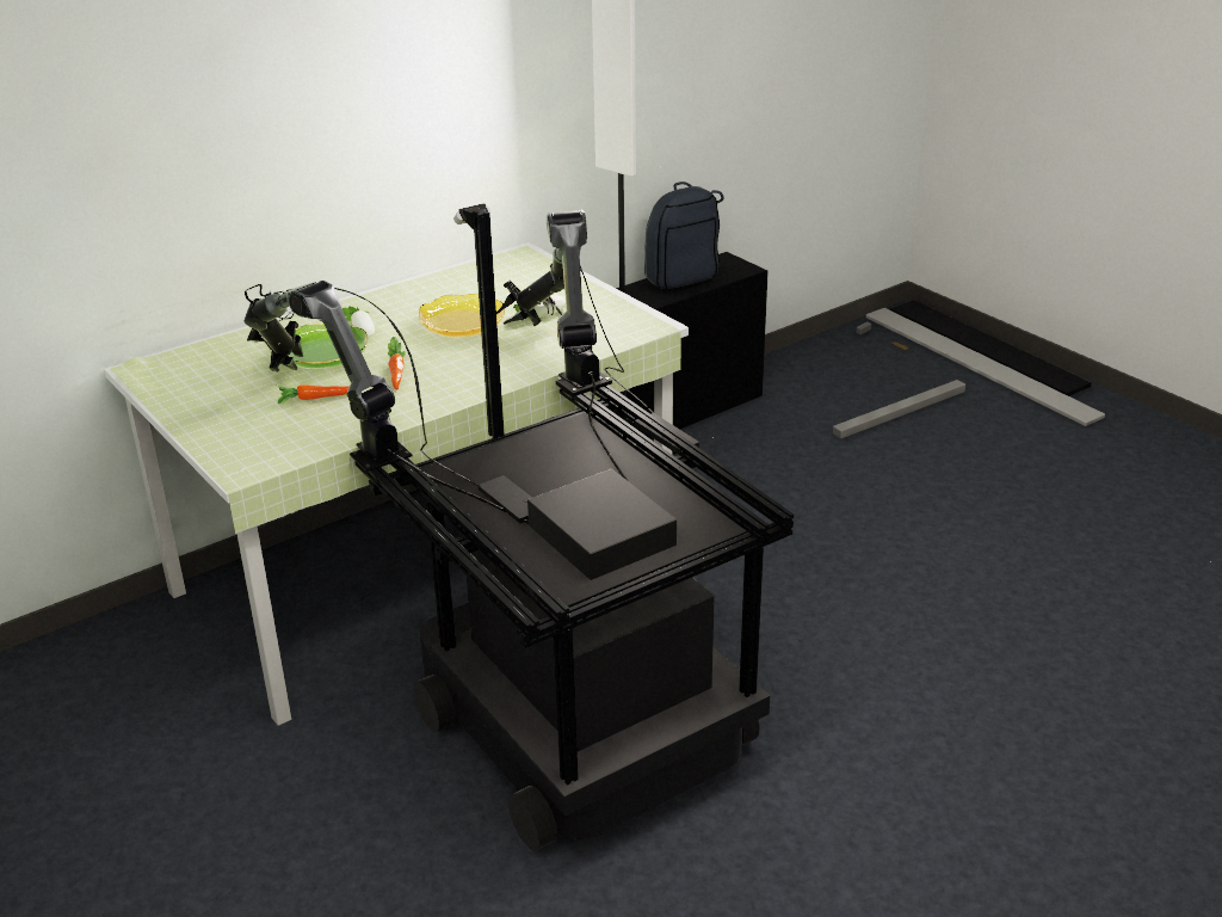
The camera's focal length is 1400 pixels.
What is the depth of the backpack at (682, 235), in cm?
487.1
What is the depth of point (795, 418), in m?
4.996
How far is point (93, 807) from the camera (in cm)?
342.3
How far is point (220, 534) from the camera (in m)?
4.247
